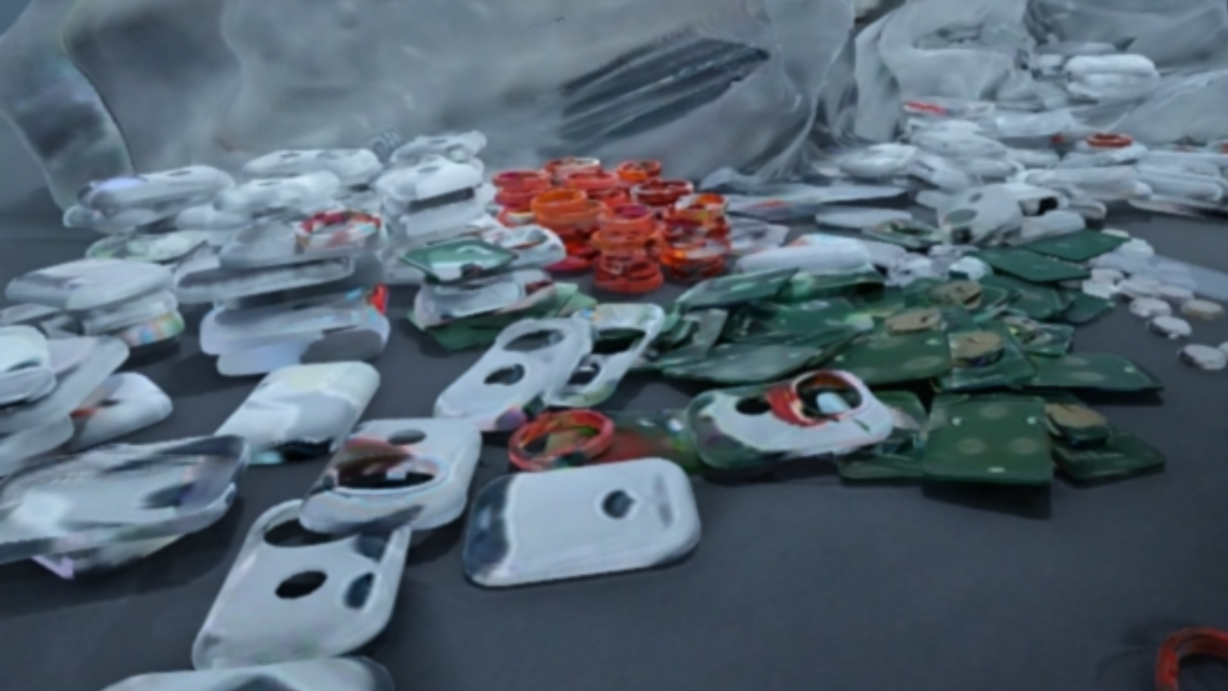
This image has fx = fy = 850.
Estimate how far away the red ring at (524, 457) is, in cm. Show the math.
Actual size ≈ 2.7 cm
Opposite edges: (508, 446), (613, 433)
Size in the image = sqrt((613 - 508)^2 + (446 - 433)^2) = 106 px
Distance from the camera = focal length * actual size / size in the image = 850 * 2.7 / 106 = 21.7 cm
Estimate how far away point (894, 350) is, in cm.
26.6
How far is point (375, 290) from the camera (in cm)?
29.8
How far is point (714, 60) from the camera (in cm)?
44.4
